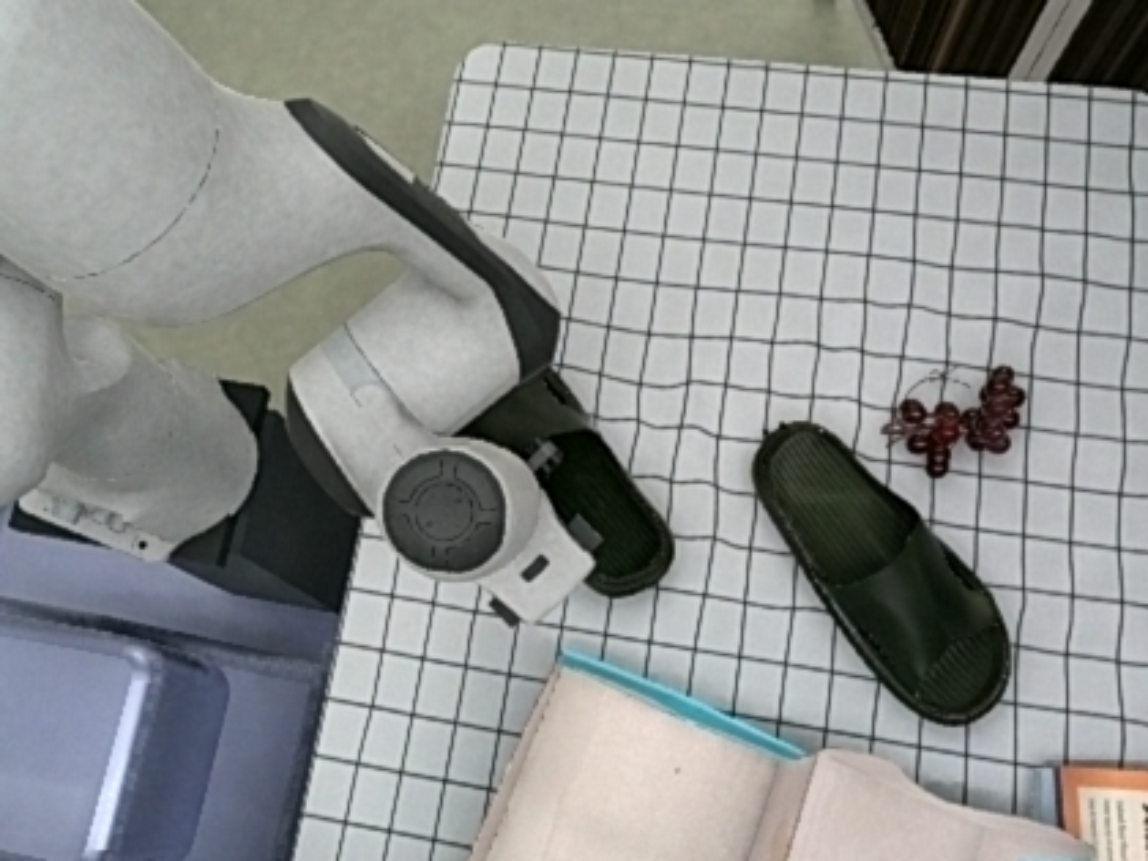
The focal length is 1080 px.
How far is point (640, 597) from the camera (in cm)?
93.2
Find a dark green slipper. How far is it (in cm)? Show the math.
Position in the image: (796, 466)
Endpoints: (760, 443), (997, 704)
Apparent size = sqrt((997 - 760)^2 + (704 - 443)^2) = 353 px
Actual size ≈ 28.0 cm
Distance from the camera = focal length * actual size / apparent size = 1080 * 28.0 / 353 = 85.7 cm
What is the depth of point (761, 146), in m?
1.042
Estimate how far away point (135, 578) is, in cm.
135.3
